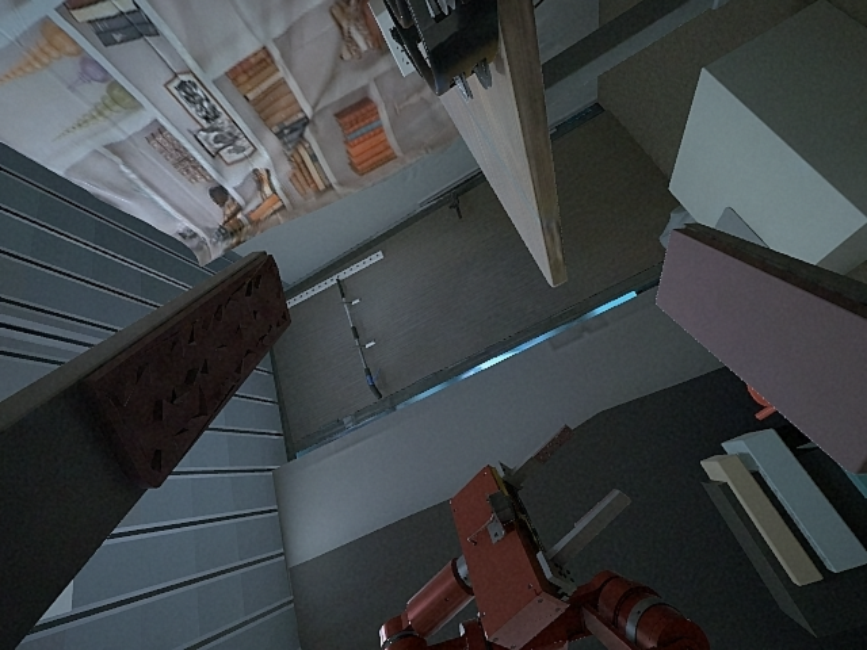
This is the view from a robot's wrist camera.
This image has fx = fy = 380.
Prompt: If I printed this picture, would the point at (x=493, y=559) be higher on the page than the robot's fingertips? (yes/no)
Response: no

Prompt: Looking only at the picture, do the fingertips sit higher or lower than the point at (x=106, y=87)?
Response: lower

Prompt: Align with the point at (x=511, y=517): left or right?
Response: right

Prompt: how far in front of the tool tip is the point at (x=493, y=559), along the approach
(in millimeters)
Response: 148 mm

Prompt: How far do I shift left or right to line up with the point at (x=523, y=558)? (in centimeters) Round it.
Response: right by 7 cm

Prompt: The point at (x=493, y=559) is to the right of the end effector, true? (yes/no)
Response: yes

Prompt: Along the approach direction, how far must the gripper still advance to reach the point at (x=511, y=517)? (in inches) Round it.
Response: 7 in

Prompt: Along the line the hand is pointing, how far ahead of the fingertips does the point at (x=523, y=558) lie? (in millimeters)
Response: 135 mm

